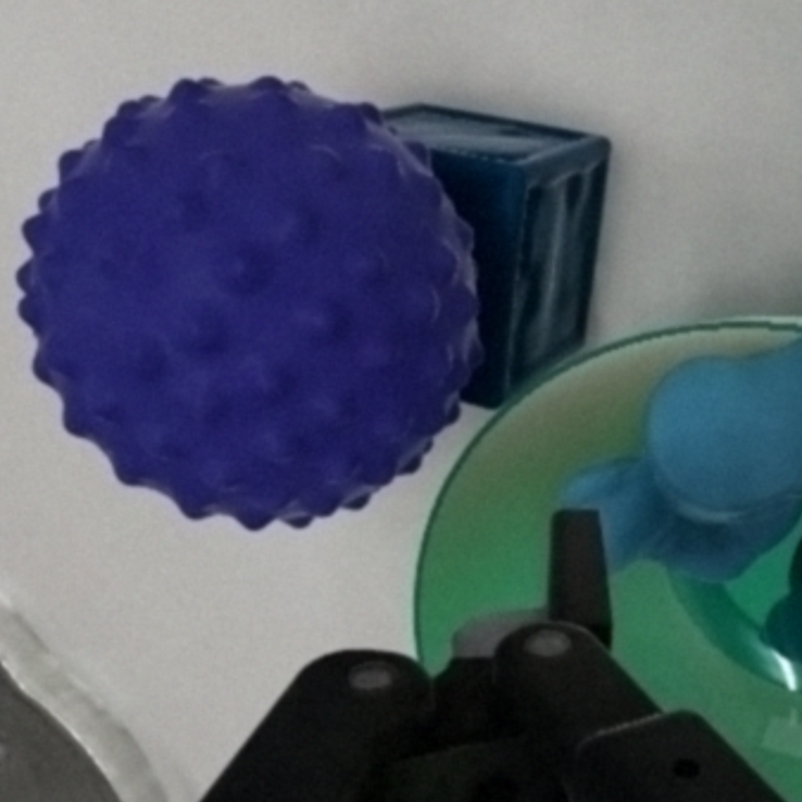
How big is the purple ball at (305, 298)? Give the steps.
Physical size ≈ 7.9 cm
Edge pixels: (19, 314), (475, 290)
Apparent size = √((475 − 19)² + (314 − 290)²) = 457 px
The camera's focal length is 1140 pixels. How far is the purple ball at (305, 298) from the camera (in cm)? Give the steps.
Depth = focal length × physical size / apparent size = 1140 × 7.9 / 457 = 19.7 cm
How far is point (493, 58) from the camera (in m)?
0.280
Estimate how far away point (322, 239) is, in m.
0.185
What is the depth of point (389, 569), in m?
0.356
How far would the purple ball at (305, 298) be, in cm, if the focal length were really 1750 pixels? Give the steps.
Depth = focal length × physical size / apparent size = 1750 × 7.9 / 457 = 30.3 cm
